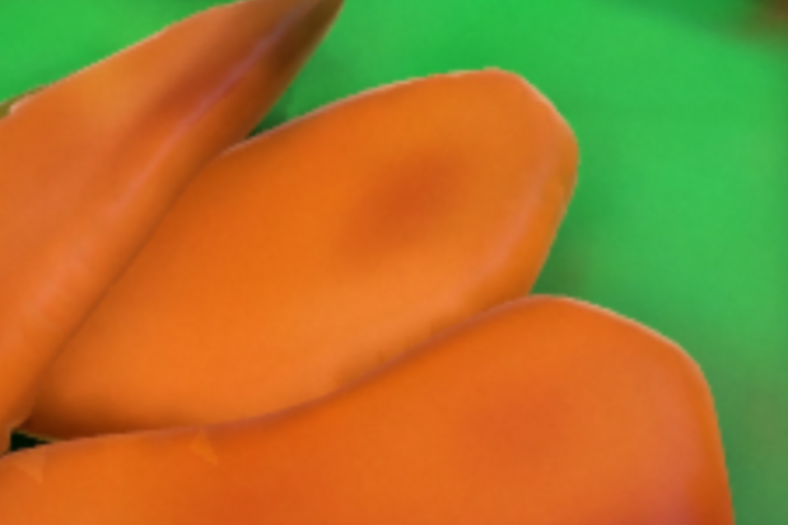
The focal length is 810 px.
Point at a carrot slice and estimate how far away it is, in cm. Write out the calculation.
Pixel: (369, 225)
Endpoints: (42, 384), (570, 129)
Span in pixels = sqrt((570 - 42)**2 + (384 - 129)**2) = 586 px
Real span ~ 5.0 cm
Distance = focal length * real span / span in pixels = 810 * 5.0 / 586 = 6.9 cm
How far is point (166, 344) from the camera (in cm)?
6.1
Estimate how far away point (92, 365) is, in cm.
6.1
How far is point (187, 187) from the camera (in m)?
0.072
